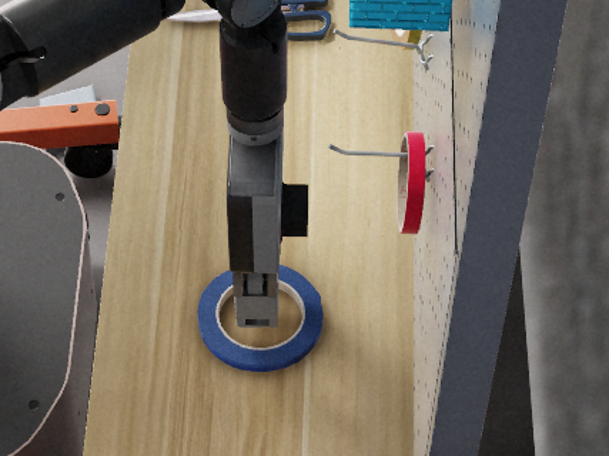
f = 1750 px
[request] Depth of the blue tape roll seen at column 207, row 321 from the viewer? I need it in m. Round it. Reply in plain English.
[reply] Depth: 1.6 m.
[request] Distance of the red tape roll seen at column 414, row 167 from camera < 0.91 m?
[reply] No
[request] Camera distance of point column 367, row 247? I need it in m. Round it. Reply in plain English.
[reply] It's 1.7 m away.
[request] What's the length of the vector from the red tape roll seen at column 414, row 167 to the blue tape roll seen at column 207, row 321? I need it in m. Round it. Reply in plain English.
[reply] I get 0.3 m.
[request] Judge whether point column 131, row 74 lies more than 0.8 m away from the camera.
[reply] Yes
